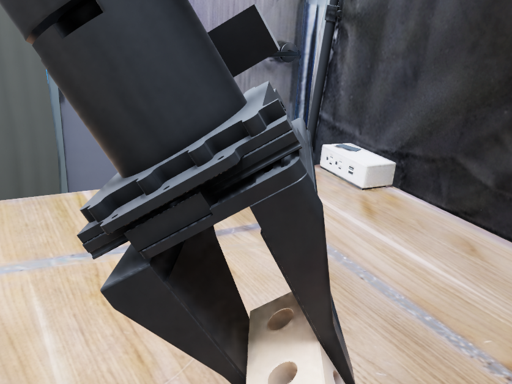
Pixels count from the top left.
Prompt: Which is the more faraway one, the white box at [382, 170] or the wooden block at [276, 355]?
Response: The white box

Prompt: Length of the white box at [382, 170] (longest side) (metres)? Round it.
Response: About 0.15 m

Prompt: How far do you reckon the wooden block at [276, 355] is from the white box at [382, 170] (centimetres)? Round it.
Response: About 76 cm

